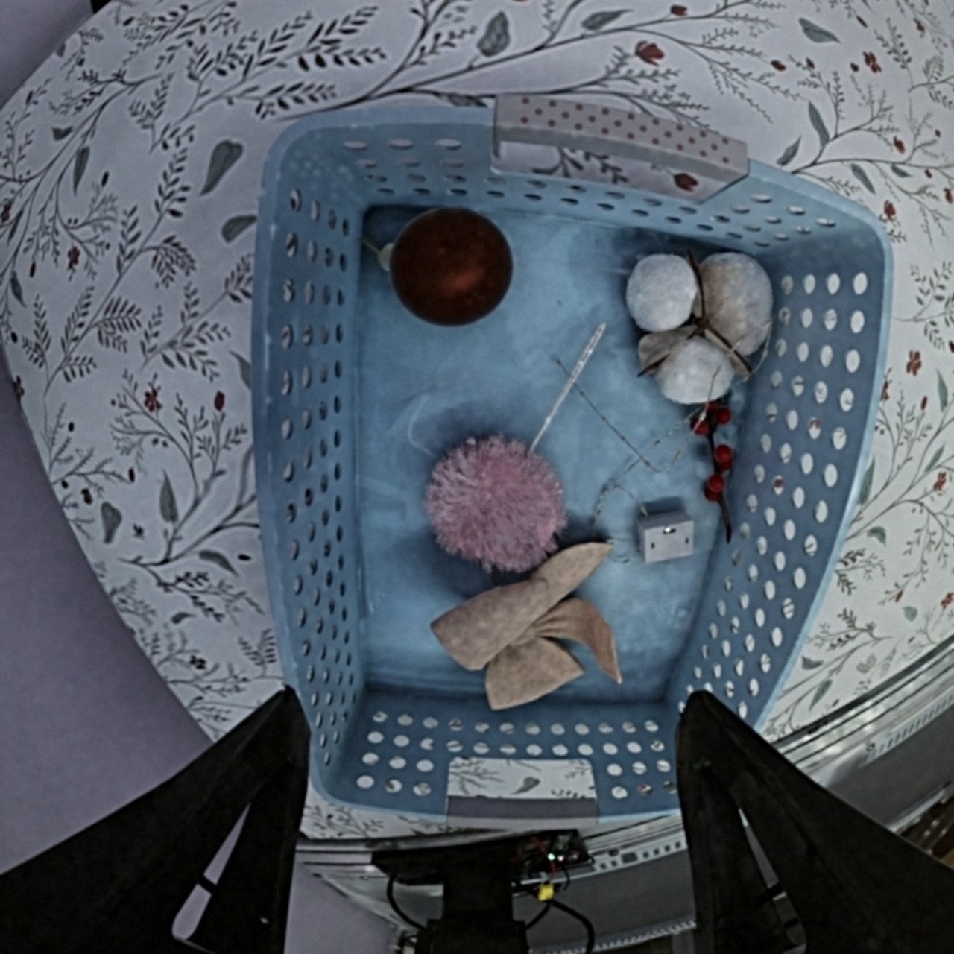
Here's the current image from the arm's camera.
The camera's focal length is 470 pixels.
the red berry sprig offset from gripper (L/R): right by 4.1 inches
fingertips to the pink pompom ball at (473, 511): 4.1 inches
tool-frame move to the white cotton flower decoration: right by 3.1 inches, up by 3.0 inches and forward by 5.0 inches
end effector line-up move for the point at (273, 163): left by 2.6 inches and up by 4.8 inches
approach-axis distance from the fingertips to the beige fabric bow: 3.6 inches
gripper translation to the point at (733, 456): right by 4.8 inches, up by 0.0 inches and forward by 5.7 inches
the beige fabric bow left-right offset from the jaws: right by 0.3 inches
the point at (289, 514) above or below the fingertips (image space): above
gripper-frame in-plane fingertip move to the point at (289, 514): left by 4.2 inches and down by 1.3 inches
